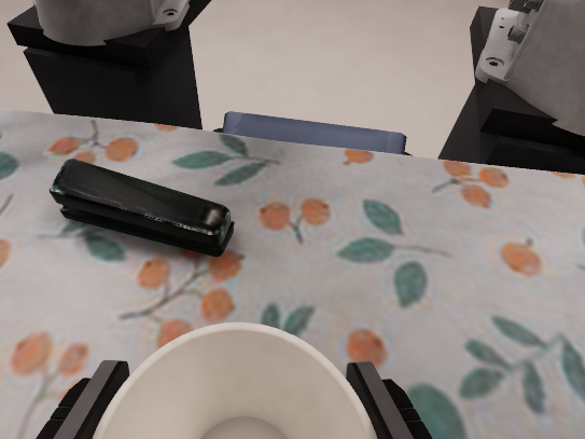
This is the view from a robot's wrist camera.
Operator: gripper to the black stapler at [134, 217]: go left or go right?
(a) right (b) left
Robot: b
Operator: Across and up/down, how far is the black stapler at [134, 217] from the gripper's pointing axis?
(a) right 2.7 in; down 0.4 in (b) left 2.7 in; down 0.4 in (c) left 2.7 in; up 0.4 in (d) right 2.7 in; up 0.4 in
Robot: c
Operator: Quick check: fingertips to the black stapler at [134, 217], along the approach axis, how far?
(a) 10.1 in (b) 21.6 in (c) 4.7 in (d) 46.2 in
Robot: c
